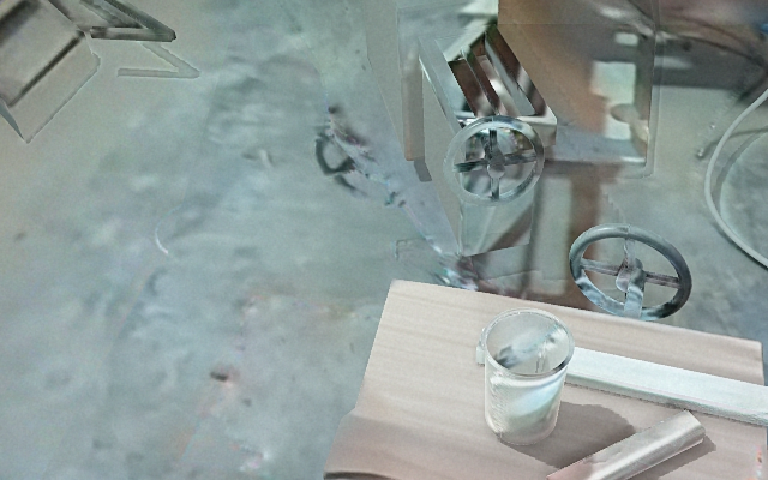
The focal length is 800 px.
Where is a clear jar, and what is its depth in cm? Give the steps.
Pixel: (540, 365)
Edge pixels: (528, 307), (528, 443)
Apparent span = 443 - 307 = 136 px
Real span ≈ 18.1 cm
Depth = focal length × real span / apparent span = 800 × 18.1 / 136 = 106.5 cm
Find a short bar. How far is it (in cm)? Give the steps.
Pixel: (663, 438)
Edge pixels: (619, 441), (635, 474)
Apparent span = √((635 - 619)² + (474 - 441)²) = 37 px
Real span ≈ 4.4 cm
Depth = focal length × real span / apparent span = 800 × 4.4 / 37 = 95.1 cm
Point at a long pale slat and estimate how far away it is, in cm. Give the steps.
Pixel: (640, 384)
Edge pixels: (665, 404), (673, 367)
Apparent span = √((673 - 665)² + (404 - 367)²) = 38 px
Real span ≈ 5.1 cm
Depth = focal length × real span / apparent span = 800 × 5.1 / 38 = 107.4 cm
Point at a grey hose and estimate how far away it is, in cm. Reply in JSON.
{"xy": [747, 250], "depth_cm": 192.7}
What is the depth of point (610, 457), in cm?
99.9
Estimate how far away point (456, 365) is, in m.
1.16
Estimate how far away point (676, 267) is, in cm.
123.8
